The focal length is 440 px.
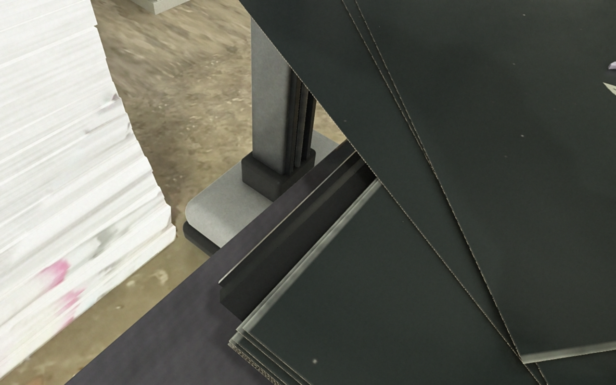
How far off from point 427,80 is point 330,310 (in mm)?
195

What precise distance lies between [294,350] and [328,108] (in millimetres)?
164

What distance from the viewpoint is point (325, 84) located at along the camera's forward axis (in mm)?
312

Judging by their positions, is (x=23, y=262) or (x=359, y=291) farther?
(x=23, y=262)

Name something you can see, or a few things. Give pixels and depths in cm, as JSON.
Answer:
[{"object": "cardboard sheet", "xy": [249, 355], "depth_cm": 19.3}]

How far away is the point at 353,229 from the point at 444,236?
4.9 cm

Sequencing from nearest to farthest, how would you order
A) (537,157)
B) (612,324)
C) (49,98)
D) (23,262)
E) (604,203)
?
(612,324) → (604,203) → (537,157) → (49,98) → (23,262)

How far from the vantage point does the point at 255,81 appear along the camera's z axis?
0.921m

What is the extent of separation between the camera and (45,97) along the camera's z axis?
74.7cm

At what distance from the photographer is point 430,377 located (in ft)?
0.622

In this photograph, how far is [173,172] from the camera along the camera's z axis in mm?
1406

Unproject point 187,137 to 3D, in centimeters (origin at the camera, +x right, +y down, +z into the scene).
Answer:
(-41.3, -19.0, 151.1)

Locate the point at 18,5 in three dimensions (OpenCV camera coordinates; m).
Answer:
(-0.423, -0.273, 0.641)

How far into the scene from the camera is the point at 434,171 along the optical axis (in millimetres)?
263

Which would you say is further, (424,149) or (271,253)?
(424,149)

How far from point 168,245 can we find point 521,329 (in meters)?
1.147

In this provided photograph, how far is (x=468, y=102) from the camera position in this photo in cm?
30.9

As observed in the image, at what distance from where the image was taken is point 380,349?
195mm
